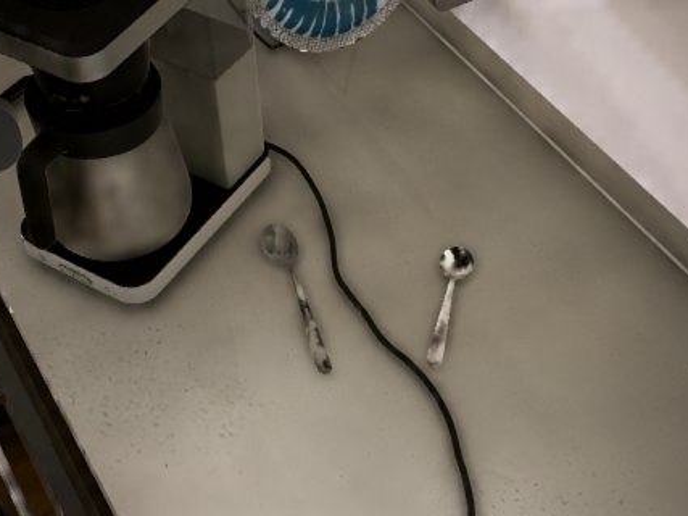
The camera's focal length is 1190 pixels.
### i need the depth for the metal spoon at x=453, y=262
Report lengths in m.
Its depth is about 1.3 metres.

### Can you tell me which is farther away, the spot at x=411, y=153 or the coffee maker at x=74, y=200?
I think the spot at x=411, y=153.

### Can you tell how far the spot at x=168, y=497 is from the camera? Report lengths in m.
Around 1.1 metres.

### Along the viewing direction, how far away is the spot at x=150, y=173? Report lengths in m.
Approximately 1.2 metres.

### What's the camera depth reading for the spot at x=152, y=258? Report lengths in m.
Estimated at 1.2 metres.

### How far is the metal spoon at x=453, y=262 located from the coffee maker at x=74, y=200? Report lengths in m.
About 0.4 metres, straight-line.

